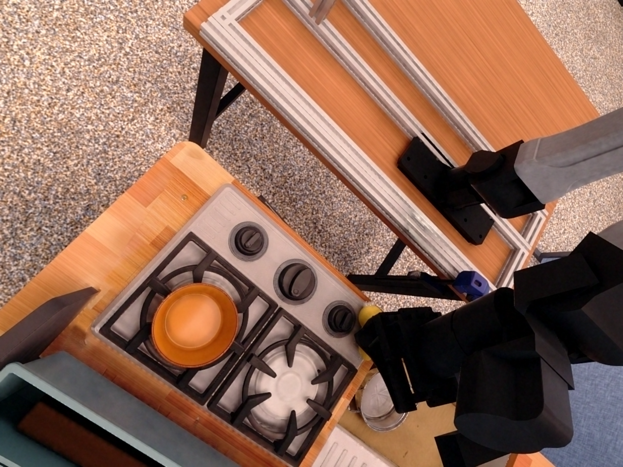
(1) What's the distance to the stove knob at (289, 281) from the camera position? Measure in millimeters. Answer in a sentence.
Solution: The stove knob at (289, 281) is at a depth of 427 mm.
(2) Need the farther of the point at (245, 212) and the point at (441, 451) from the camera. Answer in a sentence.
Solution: Given the point at (245, 212) and the point at (441, 451), the farther one from the lens is the point at (245, 212).
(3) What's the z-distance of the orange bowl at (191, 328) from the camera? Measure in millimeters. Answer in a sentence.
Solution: The camera depth at the orange bowl at (191, 328) is 370 mm.
